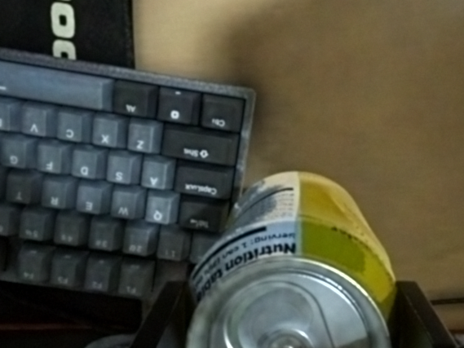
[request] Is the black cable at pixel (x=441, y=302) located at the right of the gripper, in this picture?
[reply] Yes
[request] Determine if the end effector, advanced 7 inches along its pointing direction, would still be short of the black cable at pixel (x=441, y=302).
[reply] No
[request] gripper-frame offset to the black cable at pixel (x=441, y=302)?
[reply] Right: 4.0 inches, down: 3.0 inches, forward: 5.5 inches
